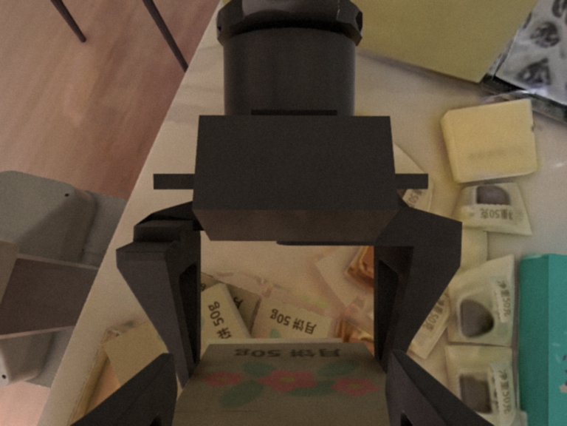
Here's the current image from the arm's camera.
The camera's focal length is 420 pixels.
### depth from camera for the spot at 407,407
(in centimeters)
Approximately 9.3 centimeters.

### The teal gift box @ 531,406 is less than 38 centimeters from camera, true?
Nope.

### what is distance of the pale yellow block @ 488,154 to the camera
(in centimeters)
Approximately 62.2 centimeters.

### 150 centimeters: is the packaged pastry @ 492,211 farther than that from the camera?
Nope.

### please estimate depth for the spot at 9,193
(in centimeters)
Approximately 99.5 centimeters.

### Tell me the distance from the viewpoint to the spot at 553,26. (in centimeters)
Approximately 68.6 centimeters.

